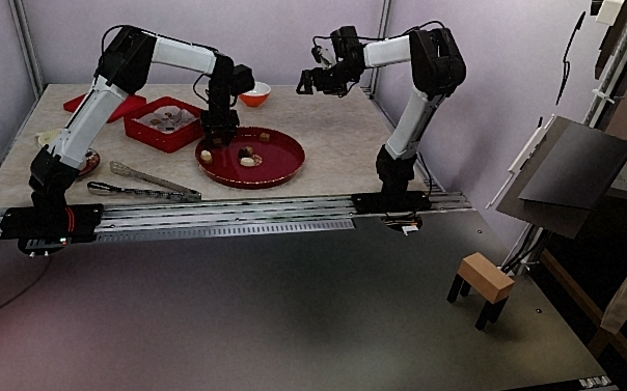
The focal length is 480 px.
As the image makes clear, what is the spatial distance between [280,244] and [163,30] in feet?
3.255

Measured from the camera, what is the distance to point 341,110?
1.656 meters

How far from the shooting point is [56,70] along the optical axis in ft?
5.375

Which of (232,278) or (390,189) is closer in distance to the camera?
(232,278)

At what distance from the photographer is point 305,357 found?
0.826 m

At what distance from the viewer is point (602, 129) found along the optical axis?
2.767 feet

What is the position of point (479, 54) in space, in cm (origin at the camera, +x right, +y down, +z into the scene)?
(41.6, -35.4, 119.8)

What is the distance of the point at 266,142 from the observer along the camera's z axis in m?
1.417

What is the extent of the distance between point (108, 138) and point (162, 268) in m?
0.577

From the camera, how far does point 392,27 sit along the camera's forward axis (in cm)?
170.7

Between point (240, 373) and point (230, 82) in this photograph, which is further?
point (230, 82)

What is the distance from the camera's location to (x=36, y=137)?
1.194 m

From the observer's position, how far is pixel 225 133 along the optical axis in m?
1.355

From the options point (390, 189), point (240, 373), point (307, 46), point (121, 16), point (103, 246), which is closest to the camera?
point (240, 373)

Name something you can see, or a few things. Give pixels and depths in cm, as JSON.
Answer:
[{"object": "brown rectangular block", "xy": [492, 278], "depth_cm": 87.1}, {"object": "red box", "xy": [132, 127], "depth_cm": 134.4}]

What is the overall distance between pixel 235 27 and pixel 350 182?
77.2 centimetres

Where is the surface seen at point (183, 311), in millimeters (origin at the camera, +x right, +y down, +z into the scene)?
(-242, 216, 879)

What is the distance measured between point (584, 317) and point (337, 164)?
1.388 metres
